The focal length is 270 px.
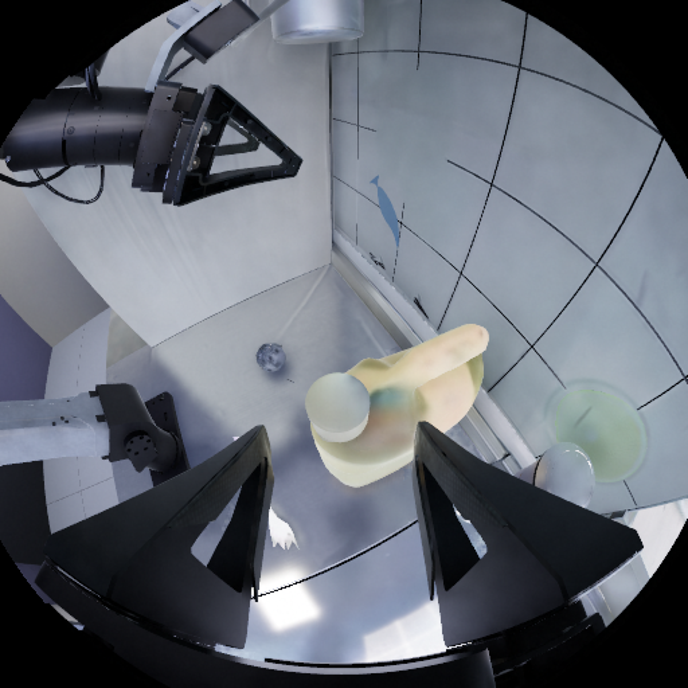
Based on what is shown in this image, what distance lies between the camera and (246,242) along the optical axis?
0.40 m

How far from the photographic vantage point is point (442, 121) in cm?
16.5

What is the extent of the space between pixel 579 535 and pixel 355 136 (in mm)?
388

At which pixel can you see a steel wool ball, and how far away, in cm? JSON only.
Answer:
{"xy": [268, 351], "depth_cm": 38.8}

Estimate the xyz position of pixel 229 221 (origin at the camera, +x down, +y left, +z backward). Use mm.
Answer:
(-181, 169, -349)

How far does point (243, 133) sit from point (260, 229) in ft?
0.70

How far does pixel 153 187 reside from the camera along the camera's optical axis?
11.3 centimetres

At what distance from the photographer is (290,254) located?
47.0 cm

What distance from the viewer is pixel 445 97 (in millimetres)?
146

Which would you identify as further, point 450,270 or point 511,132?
point 450,270

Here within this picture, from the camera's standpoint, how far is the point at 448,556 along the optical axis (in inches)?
2.41

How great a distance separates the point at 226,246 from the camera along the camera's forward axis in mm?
382

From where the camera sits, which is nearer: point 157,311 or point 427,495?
point 427,495

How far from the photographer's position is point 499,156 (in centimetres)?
14.4

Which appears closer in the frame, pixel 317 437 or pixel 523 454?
pixel 317 437

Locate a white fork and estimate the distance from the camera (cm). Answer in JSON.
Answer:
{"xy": [278, 532], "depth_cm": 27.5}

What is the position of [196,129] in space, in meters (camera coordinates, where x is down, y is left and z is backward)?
(-0.101, 0.069, -0.087)

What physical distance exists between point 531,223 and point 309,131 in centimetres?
31.1

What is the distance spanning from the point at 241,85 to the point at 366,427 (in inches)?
14.92
